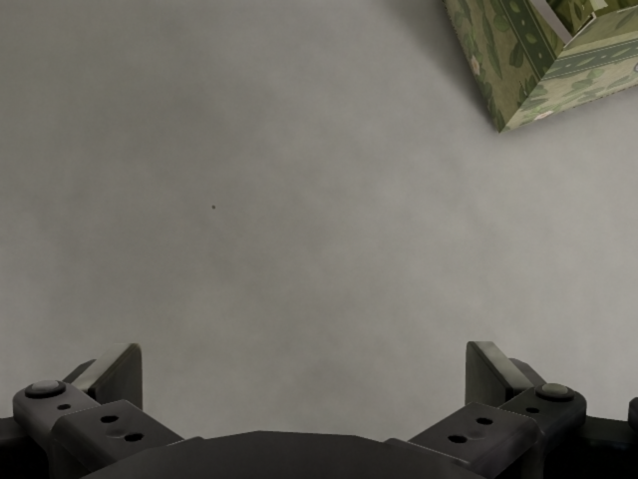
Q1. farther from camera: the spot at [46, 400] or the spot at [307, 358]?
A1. The spot at [307, 358].

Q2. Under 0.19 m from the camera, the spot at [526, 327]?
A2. No.

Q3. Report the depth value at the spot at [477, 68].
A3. 0.375 m.

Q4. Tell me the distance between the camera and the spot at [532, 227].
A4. 0.366 m.

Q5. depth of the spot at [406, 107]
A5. 0.381 m.

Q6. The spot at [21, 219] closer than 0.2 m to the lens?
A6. No.

